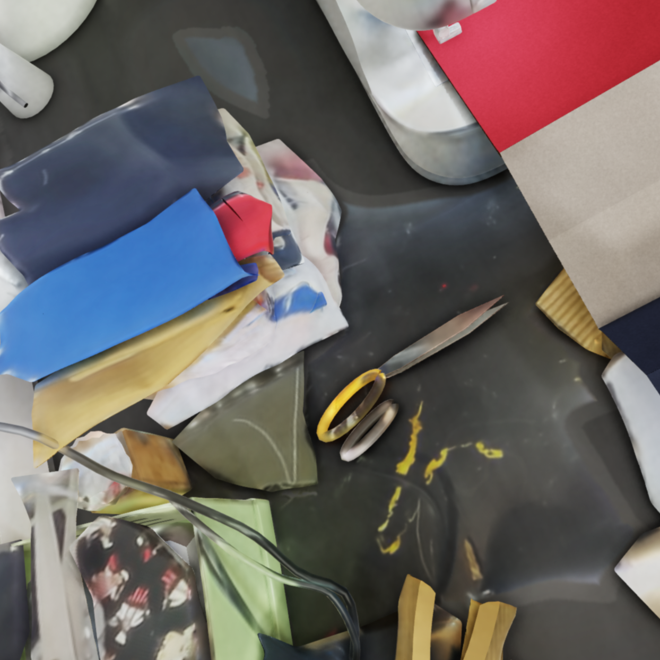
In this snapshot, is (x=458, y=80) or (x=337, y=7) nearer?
(x=458, y=80)

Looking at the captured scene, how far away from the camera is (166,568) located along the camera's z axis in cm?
42.8

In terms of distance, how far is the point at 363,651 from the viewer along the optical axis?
464 mm

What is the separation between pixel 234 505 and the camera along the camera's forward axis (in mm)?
478

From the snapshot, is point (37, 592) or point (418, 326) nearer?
point (37, 592)

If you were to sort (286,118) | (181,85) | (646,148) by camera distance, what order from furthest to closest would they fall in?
(286,118) → (181,85) → (646,148)

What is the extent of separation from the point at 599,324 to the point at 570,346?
2.17 inches

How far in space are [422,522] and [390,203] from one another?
266mm

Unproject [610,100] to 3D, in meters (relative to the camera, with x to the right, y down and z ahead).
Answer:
(0.182, -0.149, 0.431)

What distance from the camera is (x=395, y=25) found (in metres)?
0.409

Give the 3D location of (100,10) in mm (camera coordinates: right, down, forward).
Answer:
(-268, -373, 778)

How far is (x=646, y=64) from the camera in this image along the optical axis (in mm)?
426

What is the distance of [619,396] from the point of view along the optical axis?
440mm

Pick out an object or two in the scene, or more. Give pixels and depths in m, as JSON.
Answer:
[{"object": "scissors", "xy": [450, 330], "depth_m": 0.507}, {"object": "bright blue cloth", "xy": [94, 315], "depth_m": 0.448}]

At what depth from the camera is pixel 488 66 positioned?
469 mm

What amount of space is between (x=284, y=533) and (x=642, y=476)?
265 millimetres

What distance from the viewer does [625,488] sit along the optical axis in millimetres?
450

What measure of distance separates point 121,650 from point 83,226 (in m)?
0.284
